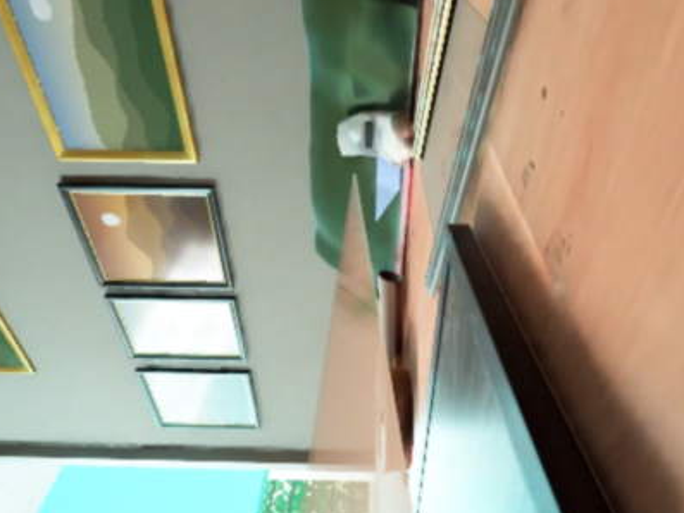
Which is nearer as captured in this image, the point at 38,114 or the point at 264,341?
the point at 38,114

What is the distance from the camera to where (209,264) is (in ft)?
4.873

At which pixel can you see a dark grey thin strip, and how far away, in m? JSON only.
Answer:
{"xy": [490, 74], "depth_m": 0.278}

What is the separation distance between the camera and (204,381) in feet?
5.878

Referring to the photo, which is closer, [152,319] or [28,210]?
[28,210]

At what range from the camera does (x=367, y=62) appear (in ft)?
2.900

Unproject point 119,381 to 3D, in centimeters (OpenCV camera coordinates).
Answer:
(-88.2, 50.5, 182.3)

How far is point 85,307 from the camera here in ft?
5.307

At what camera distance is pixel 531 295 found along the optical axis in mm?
214

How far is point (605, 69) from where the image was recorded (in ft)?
0.522

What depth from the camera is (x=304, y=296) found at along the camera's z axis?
1.548 metres

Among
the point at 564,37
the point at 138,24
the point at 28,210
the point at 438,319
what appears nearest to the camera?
the point at 564,37

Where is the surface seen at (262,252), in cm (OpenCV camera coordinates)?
(-24.6, -0.5, 145.9)

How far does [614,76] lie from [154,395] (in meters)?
1.999

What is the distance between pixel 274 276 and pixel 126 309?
54.4cm

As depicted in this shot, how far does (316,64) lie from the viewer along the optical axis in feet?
3.388

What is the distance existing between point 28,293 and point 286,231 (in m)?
0.935

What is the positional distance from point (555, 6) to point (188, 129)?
1164mm
